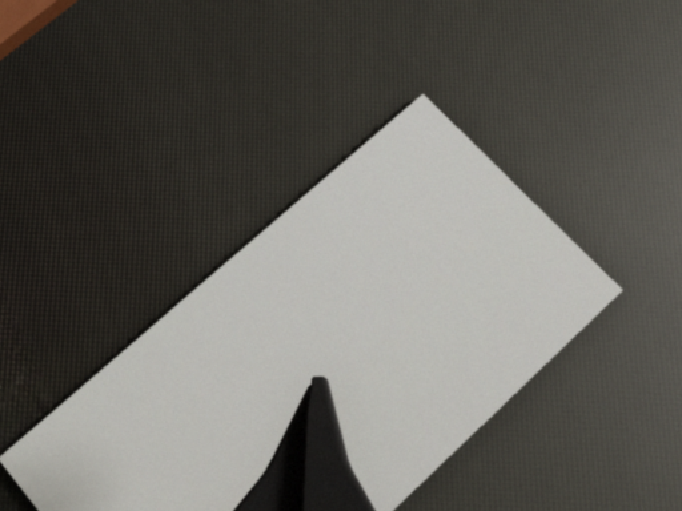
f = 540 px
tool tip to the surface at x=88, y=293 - 11.2cm
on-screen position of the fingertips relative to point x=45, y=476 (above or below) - above
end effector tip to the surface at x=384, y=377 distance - 5.9cm
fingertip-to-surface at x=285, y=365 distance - 5.9cm
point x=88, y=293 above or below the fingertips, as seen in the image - above
